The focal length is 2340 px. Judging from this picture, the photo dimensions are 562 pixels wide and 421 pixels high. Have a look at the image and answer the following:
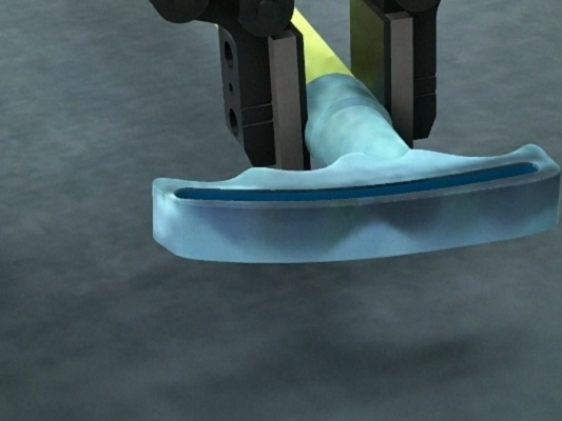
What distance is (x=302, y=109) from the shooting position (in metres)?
0.502

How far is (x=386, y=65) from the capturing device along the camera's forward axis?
504 mm

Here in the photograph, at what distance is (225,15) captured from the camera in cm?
49.2

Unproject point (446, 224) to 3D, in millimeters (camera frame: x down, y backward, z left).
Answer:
(3, -467, -33)

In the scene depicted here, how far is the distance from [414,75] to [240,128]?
4.0 cm

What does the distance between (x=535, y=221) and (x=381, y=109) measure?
0.155ft

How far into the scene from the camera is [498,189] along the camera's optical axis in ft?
1.536

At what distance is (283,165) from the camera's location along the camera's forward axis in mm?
507

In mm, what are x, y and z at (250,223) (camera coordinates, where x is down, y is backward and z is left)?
(3, -459, 6)

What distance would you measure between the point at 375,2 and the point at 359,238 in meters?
0.067

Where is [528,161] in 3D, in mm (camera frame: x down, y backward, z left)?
(-10, -479, -51)

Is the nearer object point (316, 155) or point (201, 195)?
point (201, 195)

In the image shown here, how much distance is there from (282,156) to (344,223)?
0.048 metres

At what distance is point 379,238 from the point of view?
0.464 metres

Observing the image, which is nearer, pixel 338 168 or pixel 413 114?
pixel 338 168

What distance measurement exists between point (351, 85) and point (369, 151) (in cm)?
2.9

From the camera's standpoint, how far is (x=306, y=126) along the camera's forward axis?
504 millimetres

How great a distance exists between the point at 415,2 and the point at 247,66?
0.038 metres

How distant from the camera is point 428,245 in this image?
468 millimetres

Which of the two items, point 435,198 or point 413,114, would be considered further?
point 413,114

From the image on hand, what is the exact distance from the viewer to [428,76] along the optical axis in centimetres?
51.4
